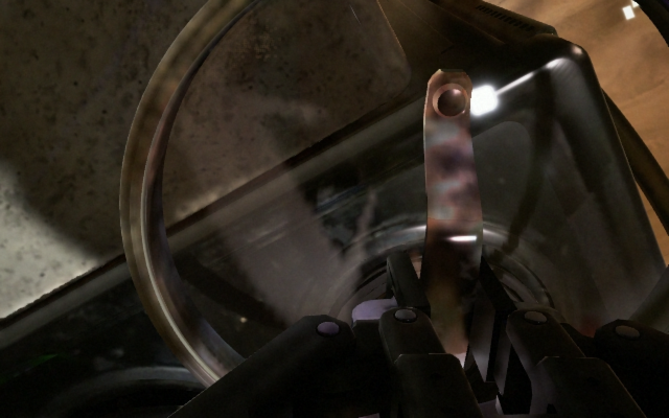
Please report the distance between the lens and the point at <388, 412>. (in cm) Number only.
12.5
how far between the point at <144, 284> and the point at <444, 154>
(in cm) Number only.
12.3
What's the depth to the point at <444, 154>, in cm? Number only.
15.1
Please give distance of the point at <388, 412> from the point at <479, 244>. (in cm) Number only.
4.9
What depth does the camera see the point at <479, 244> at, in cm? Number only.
14.2
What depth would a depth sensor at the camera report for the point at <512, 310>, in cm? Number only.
13.3
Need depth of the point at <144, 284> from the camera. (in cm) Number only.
20.1
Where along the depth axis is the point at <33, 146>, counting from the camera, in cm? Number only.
34.4
